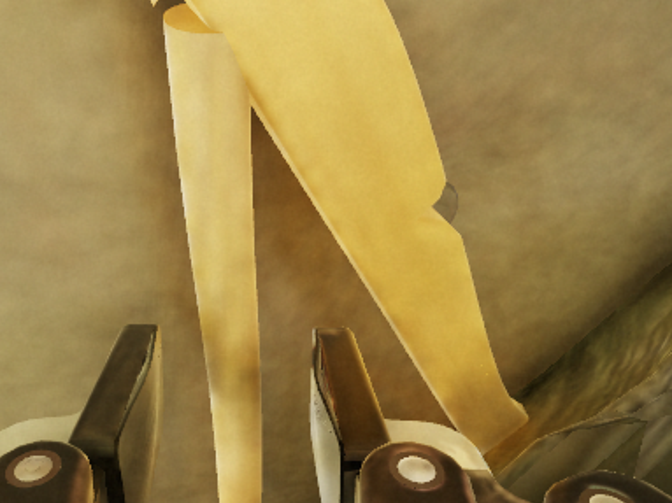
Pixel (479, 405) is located 0.08 metres from the end effector's fingertips.
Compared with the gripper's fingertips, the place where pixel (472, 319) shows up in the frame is higher.
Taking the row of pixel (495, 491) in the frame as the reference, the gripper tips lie above it.
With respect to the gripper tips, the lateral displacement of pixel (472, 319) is 0.05 metres to the right.
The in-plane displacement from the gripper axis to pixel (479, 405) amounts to 0.06 metres to the right and 0.03 metres down.
